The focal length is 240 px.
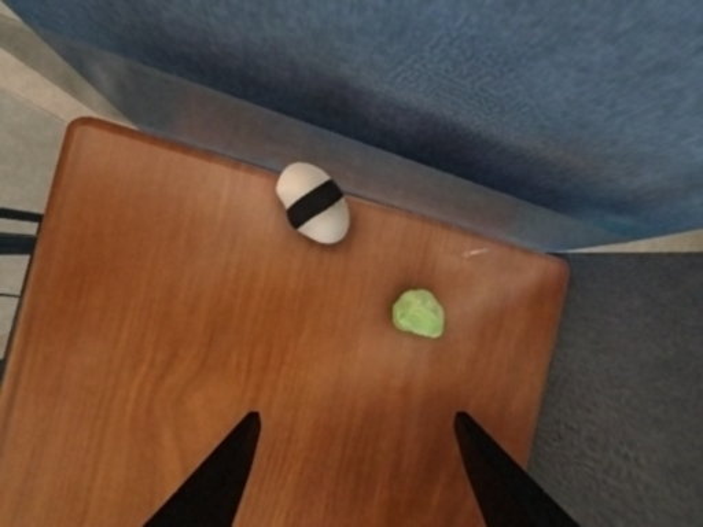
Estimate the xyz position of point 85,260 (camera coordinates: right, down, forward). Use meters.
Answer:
(-0.164, -0.002, 0.151)

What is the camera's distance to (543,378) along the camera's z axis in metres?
0.23

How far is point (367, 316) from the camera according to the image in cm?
19.0

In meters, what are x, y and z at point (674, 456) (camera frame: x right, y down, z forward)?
(0.204, 0.121, 0.154)

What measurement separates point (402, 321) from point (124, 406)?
0.625 feet

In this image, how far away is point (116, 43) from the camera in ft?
0.54

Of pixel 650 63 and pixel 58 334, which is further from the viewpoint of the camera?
pixel 58 334

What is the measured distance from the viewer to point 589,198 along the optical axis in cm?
23.9

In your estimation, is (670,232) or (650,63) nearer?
(650,63)

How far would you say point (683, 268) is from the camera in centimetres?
16.9

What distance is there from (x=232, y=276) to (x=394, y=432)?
177 millimetres

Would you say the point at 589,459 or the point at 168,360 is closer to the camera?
the point at 168,360

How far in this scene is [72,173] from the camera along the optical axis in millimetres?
148

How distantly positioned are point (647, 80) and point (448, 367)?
0.22 m

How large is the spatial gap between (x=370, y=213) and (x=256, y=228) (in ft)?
0.28

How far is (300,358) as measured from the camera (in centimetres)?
18.1

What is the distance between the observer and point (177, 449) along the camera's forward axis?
16.6 centimetres
